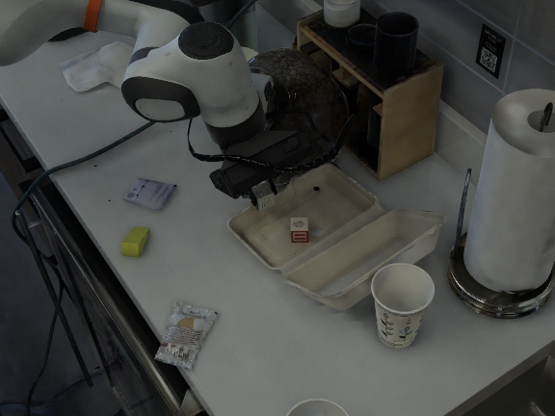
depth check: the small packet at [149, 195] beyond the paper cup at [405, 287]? Yes
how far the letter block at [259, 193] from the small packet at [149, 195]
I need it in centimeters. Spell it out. Twenty-three centimetres
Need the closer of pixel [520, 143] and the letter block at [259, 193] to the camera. Pixel [520, 143]
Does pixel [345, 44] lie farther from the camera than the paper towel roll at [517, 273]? Yes
